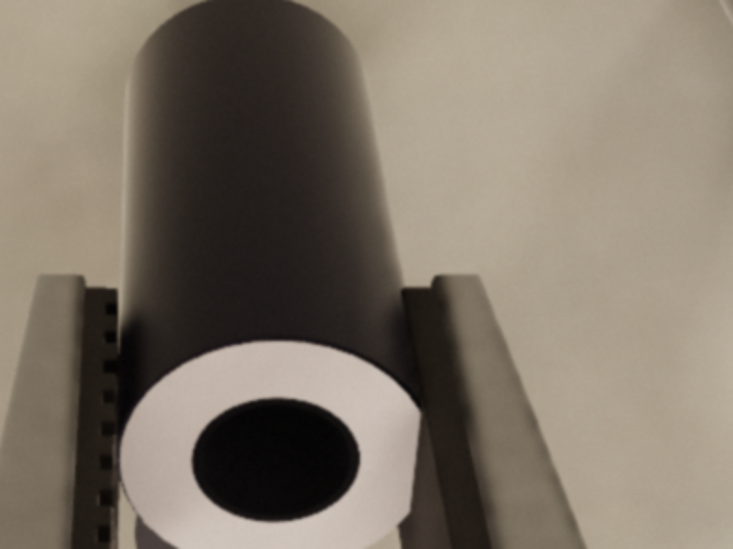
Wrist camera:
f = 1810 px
Question: Seen from the camera, which is farther off, the black roll at [278, 283] or the surface at [169, 59]?
Answer: the surface at [169, 59]

Question: closer one? the surface at [145, 422] / the surface at [259, 105]
Answer: the surface at [145, 422]

Question: Report the depth value at the surface at [359, 328].
Answer: 15.4 centimeters

Question: how far away is the surface at [280, 250] from the camera in this shot
Answer: 15.9 centimeters

